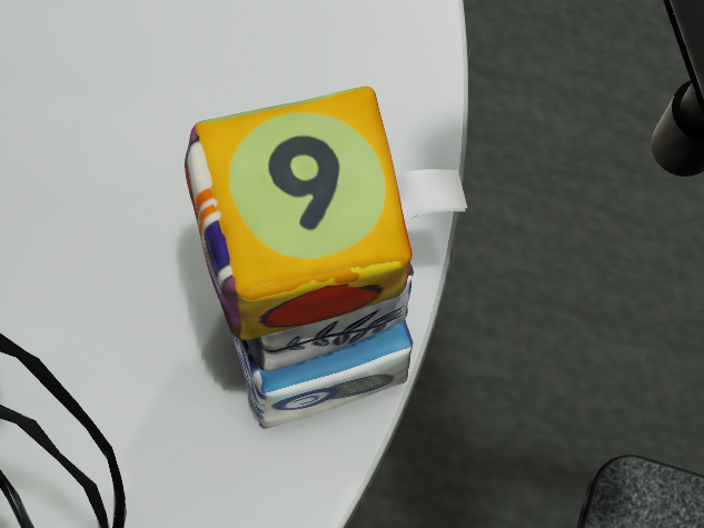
The range from the camera to the surface at (179, 332) is 94 cm.
The range from the camera to the multicolored cube seen at (275, 220) is 71 cm.
The range from the camera to the surface at (582, 460) is 167 cm.
The range from the camera to the surface at (349, 19) is 99 cm.
The range from the camera to the surface at (387, 252) is 71 cm.
The range from the camera to the surface at (445, 329) is 170 cm.
